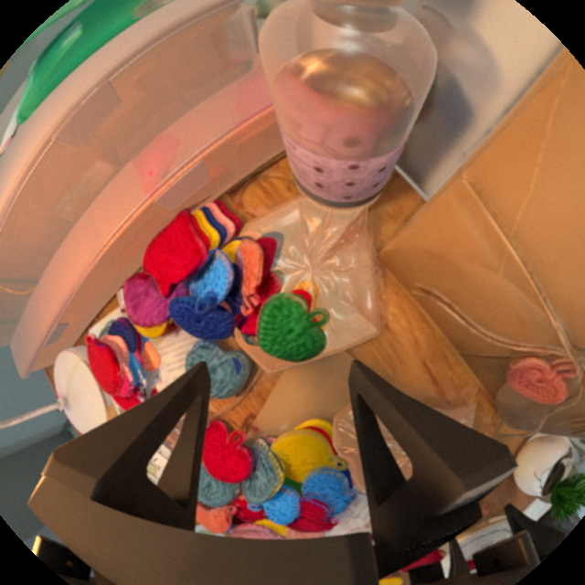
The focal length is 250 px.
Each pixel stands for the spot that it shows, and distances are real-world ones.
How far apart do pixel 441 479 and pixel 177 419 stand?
76 mm

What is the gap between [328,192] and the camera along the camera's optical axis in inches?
5.30

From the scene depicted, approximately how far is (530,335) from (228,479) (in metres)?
0.214

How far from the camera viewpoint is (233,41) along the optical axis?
0.294 feet

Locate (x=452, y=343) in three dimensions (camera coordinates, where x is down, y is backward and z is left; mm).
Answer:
(36, -151, -112)

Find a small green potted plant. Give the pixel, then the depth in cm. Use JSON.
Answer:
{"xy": [523, 462], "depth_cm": 12.9}

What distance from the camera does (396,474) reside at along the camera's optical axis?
74mm

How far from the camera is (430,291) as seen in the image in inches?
5.46

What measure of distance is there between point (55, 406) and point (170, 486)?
223 millimetres

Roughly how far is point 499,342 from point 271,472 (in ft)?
0.541

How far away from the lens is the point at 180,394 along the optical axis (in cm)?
7.3

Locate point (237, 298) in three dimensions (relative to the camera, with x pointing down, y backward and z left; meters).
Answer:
(0.004, -0.154, 0.034)

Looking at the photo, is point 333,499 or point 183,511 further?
point 333,499

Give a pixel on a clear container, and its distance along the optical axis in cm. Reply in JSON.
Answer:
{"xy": [374, 88], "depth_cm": 5.6}

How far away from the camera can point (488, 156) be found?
2.53 inches

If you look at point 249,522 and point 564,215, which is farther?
point 249,522

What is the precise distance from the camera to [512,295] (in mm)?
86

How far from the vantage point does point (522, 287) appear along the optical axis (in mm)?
78

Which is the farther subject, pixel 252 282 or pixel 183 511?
pixel 252 282
